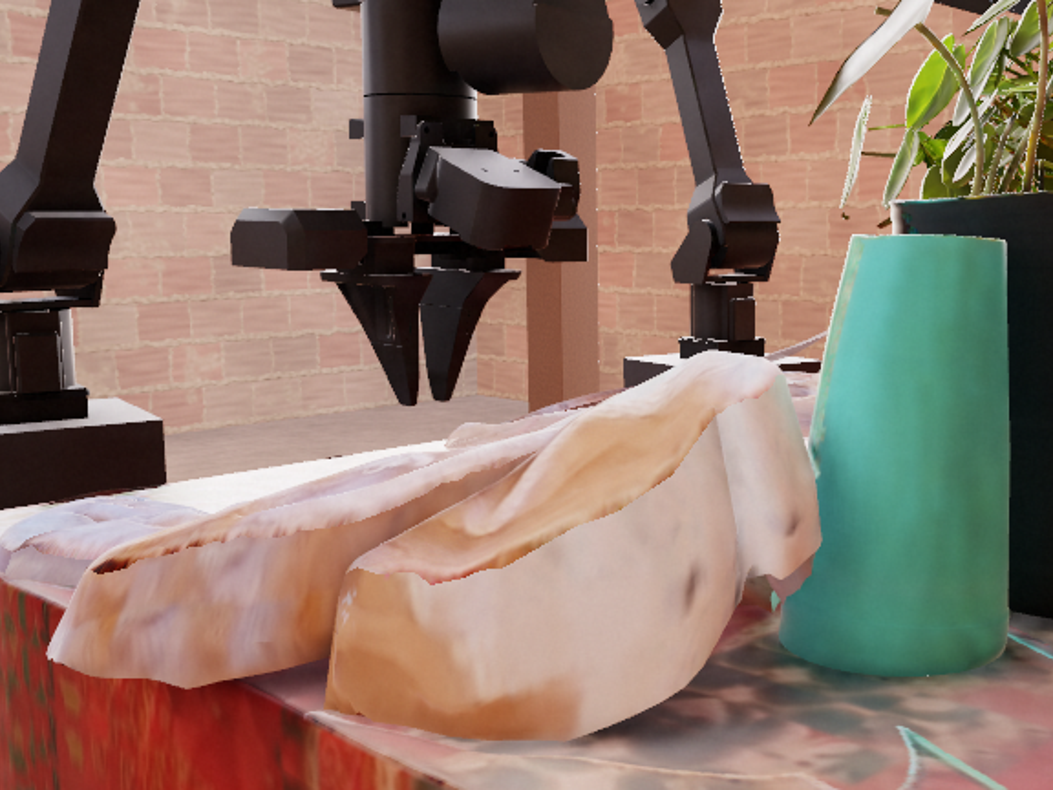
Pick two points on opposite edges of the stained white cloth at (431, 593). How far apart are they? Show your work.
Actual size ≈ 21.8 cm
Opposite edges: (89, 675), (816, 503)
Size in pixels = sqrt((816 - 89)^2 + (675 - 503)^2) = 747 px
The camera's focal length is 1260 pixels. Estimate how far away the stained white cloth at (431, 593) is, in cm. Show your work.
Distance = focal length * actual size / size in pixels = 1260 * 21.8 / 747 = 36.8 cm
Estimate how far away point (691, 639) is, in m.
0.332
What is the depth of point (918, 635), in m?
0.365
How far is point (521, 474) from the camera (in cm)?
40.5
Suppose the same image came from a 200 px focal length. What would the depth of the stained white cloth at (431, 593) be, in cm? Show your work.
Distance = focal length * actual size / size in pixels = 200 * 21.8 / 747 = 5.8 cm
